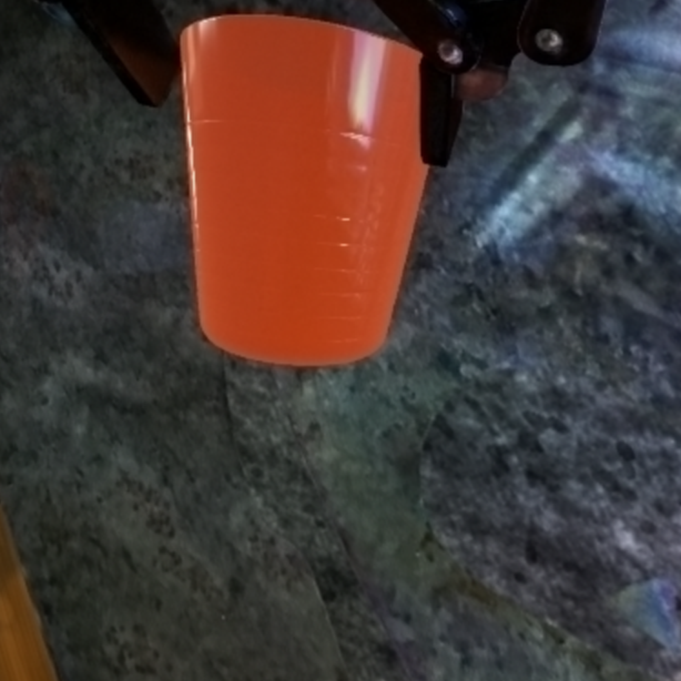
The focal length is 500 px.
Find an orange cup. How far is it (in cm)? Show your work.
Location: (310, 152)
Edges: (298, 18), (321, 365)
Size in the image = √((321 - 298)² + (365 - 18)²) = 348 px
True size ≈ 8.4 cm
Distance = focal length × true size / size in the image = 500 × 8.4 / 348 = 12.1 cm
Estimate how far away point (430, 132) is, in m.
0.127
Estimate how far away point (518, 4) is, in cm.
9.1
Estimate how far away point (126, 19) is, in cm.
13.7
